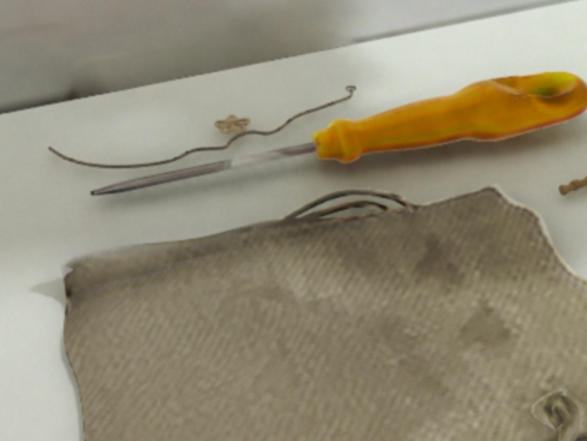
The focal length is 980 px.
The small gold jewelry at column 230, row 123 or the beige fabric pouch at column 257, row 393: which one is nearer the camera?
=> The beige fabric pouch
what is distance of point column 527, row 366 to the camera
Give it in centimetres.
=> 22.8 centimeters
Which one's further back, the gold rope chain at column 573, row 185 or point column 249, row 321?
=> The gold rope chain at column 573, row 185
